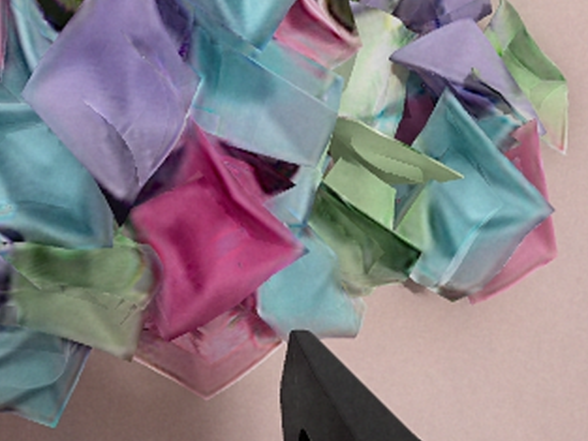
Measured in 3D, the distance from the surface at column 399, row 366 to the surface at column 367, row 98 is 4 inches.
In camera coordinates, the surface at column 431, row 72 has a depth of 10 inches.
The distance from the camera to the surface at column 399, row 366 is 10 inches.
